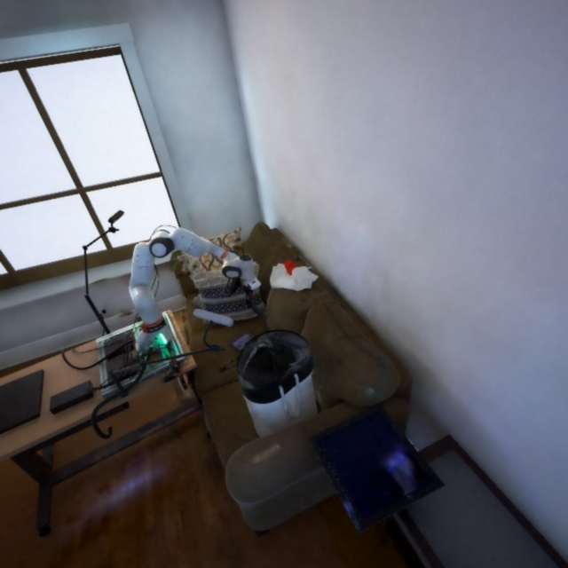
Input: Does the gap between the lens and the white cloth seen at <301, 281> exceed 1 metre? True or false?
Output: True.
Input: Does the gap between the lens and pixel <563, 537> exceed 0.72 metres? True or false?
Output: True.
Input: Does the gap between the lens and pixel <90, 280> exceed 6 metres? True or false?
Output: False.
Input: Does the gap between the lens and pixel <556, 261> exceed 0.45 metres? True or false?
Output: True.
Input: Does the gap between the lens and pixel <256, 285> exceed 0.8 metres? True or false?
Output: True.
